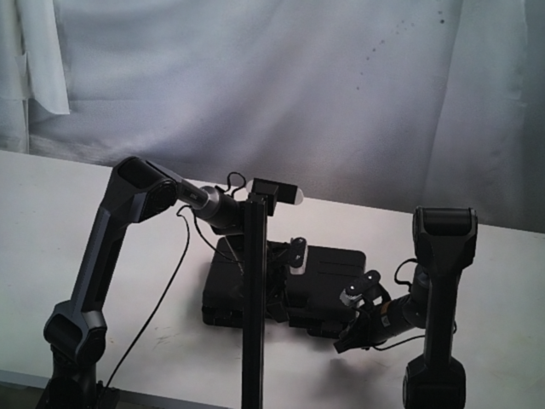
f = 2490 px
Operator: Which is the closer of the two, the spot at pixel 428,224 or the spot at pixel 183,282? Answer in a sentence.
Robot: The closer one is the spot at pixel 428,224.
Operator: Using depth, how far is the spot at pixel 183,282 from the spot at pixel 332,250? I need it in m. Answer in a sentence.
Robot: I'd say 0.28 m.
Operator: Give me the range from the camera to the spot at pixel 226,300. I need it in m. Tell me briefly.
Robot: Maybe 4.37 m.
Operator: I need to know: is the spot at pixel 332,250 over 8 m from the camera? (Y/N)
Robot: N.
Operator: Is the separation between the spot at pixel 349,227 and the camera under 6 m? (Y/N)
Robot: Y.
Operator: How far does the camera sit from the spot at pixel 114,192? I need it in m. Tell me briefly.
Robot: Around 4.02 m.
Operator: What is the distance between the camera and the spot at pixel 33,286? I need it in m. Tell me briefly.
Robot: Depth: 4.49 m.
